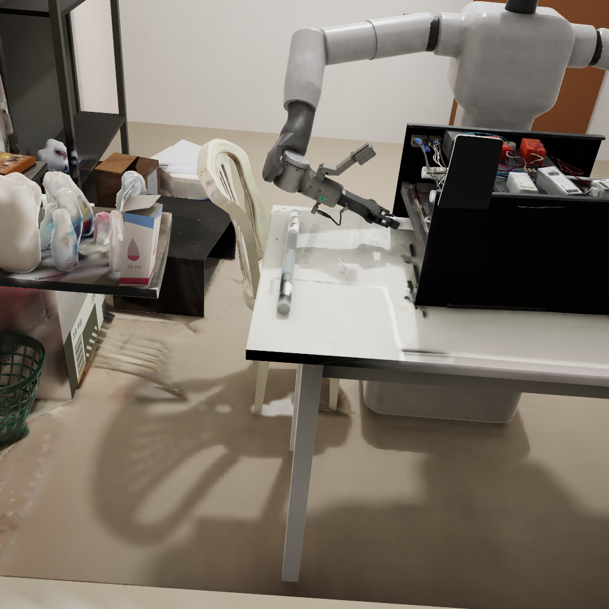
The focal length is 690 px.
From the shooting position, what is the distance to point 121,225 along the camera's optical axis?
3.834 feet

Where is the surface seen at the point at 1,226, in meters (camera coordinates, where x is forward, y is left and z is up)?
(1.132, 0.497, 0.127)

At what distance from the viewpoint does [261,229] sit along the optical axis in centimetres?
211.8

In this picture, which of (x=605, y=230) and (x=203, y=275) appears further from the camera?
(x=203, y=275)

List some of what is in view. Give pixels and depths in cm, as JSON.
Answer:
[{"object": "small whitish bottle", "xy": [68, 240], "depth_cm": 117.1}, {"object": "green waste basket", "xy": [10, 416], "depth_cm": 207.0}, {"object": "ink carton", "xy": [145, 232], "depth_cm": 113.1}, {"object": "white plastic chair", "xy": [257, 223], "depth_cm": 209.9}, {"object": "fluorescent tube", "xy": [287, 275], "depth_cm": 141.3}]

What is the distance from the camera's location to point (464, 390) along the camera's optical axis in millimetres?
2064

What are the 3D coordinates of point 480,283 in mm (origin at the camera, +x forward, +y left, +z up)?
(1374, -351, 41)

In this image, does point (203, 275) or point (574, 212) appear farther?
point (203, 275)

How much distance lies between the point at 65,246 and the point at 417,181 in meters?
0.82

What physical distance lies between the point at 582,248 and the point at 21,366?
1562 millimetres

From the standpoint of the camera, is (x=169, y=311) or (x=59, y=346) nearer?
(x=59, y=346)

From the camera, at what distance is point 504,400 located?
6.831ft

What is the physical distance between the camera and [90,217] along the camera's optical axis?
128.8cm

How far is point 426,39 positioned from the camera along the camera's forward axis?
1.66 m

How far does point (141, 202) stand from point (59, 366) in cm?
111.3

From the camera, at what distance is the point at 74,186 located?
1253 mm

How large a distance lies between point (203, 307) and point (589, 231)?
1529 mm

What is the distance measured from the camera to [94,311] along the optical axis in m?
2.36
